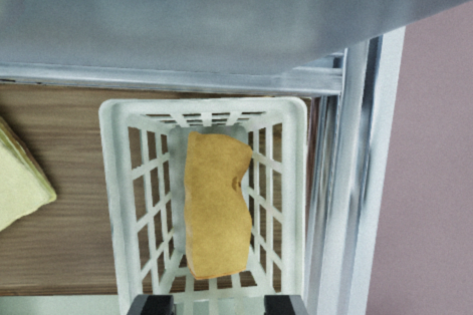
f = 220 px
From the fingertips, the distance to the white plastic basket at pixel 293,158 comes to 7.8cm.
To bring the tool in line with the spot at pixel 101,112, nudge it left.
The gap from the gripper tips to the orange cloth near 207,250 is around 4.7cm.
